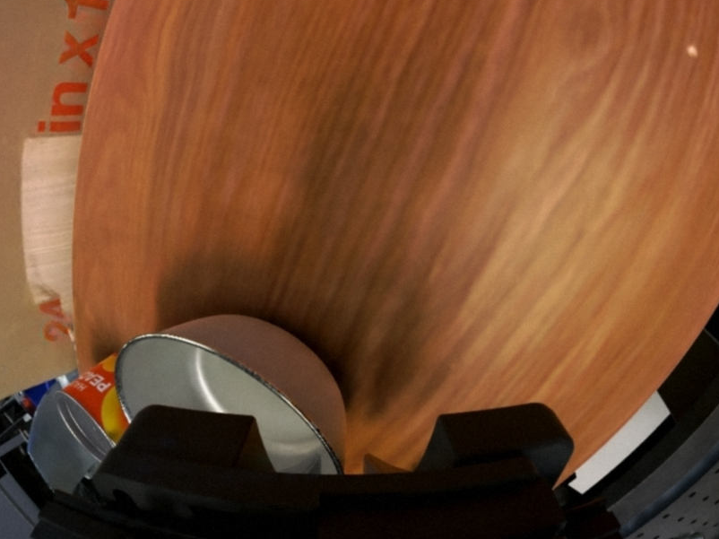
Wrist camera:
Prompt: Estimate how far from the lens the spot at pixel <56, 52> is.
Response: Approx. 129 millimetres

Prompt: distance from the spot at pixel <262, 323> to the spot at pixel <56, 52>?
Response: Approx. 201 millimetres

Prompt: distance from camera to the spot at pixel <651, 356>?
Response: Approx. 125 millimetres

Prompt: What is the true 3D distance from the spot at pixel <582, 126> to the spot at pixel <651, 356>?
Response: Approx. 107 millimetres

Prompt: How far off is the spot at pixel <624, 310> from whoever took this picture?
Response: Approx. 123 millimetres

